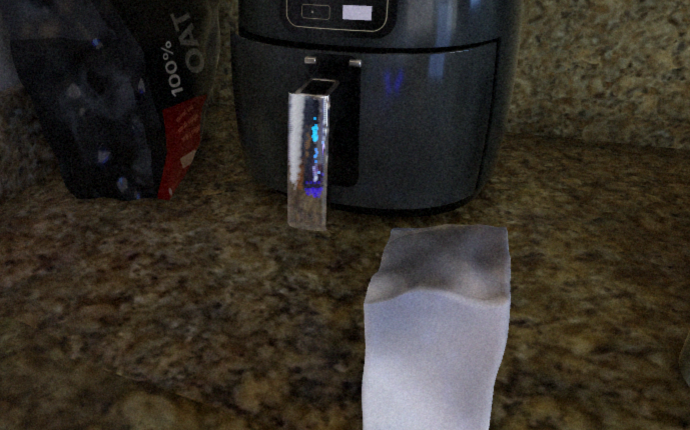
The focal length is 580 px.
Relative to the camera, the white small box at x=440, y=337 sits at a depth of 11.9 in.
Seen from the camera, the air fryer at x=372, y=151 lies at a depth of 20.4 in.
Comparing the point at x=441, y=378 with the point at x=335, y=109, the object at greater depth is the point at x=335, y=109.
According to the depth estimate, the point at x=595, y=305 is 18.7 in from the camera.
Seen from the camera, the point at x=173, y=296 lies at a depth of 18.6 in.
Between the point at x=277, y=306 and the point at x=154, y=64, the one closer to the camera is the point at x=277, y=306.
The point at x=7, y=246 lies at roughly 20.8 in from the camera.
